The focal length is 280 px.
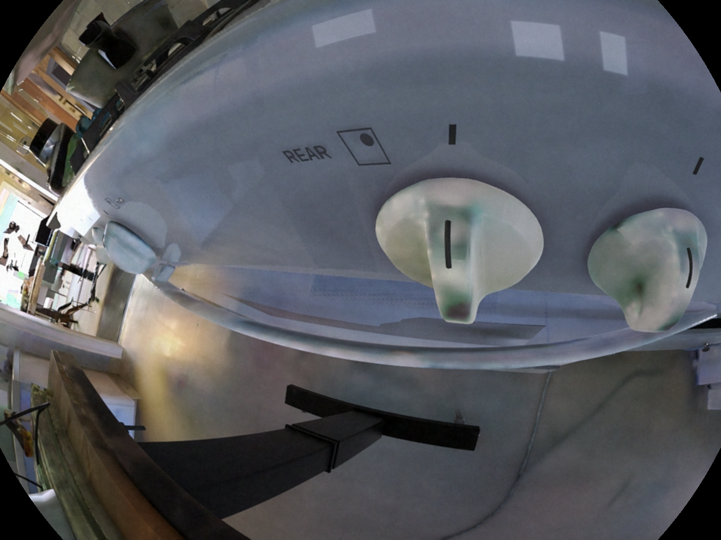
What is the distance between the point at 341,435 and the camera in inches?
18.33

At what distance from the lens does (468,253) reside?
0.062 m

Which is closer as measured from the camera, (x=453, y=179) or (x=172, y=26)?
(x=453, y=179)

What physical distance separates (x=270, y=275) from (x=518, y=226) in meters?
0.177

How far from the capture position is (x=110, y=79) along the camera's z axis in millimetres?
147

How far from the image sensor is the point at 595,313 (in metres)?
0.135

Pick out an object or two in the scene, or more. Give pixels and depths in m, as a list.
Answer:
- stove knob [445,217]: 0.064 m
- pot [132,62]: 0.151 m

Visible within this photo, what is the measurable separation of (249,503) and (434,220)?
345 millimetres

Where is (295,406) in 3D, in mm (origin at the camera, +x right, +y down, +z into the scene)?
(-216, 456, 826)

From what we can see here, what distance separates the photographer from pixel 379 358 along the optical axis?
6.50 inches

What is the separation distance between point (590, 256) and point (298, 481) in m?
0.425

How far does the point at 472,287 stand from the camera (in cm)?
7.3

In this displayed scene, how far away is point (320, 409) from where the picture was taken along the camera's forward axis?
0.790m

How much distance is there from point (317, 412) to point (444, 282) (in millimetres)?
867

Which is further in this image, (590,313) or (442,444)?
(442,444)

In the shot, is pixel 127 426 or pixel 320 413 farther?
pixel 320 413

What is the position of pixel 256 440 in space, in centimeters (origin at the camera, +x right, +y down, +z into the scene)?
(-15.1, 24.7, 32.8)

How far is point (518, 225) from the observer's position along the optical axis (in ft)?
0.210
